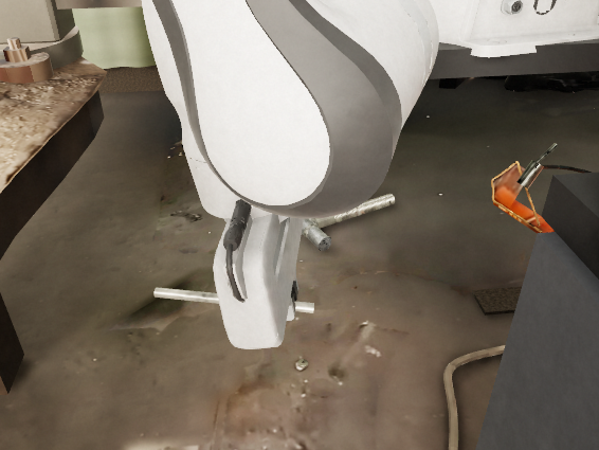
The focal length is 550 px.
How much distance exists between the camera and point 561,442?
283 mm

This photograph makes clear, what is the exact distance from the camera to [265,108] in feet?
0.738

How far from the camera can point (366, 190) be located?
25.4cm

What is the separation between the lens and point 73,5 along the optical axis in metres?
0.514

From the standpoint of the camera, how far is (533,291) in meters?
0.300

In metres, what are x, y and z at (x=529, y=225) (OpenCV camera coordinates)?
(0.316, 0.000, 0.762)

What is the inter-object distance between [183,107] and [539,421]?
10.97 inches

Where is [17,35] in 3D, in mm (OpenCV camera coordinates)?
(-267, -179, 512)

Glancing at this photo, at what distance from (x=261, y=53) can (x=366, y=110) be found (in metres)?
0.048

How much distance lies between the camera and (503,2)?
19.13 inches

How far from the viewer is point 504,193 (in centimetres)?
79.9

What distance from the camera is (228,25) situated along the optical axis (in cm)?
22.2

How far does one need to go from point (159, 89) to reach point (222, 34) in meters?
1.505

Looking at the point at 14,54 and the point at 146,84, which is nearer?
the point at 14,54

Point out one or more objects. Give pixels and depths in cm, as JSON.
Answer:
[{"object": "long thin cable", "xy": [474, 355], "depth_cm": 73.9}, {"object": "slender silver metal rod", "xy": [159, 292], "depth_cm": 48.8}]

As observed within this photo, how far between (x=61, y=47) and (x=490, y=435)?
0.498 meters

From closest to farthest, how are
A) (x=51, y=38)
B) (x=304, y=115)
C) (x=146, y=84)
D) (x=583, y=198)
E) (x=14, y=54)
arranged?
(x=304, y=115) < (x=583, y=198) < (x=14, y=54) < (x=51, y=38) < (x=146, y=84)

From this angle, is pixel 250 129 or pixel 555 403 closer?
pixel 250 129
